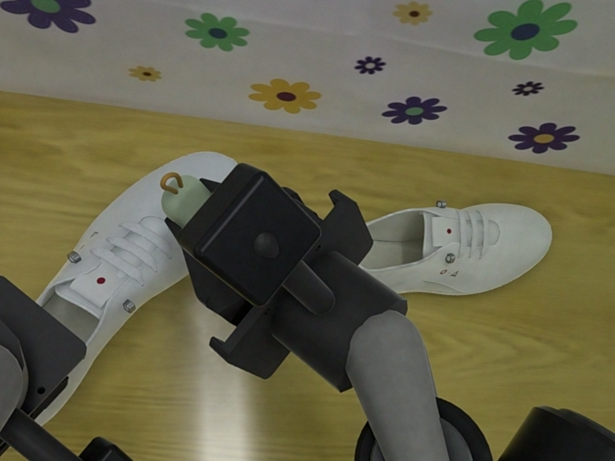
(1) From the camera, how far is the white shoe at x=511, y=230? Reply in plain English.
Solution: Its depth is about 0.560 m.
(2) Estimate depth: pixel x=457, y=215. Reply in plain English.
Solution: Close to 0.527 m.
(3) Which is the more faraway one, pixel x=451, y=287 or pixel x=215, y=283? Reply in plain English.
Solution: Pixel x=451, y=287, I'd say.
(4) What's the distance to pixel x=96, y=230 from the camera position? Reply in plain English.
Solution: About 0.421 m from the camera.
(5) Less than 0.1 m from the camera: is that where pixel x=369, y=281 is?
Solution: no
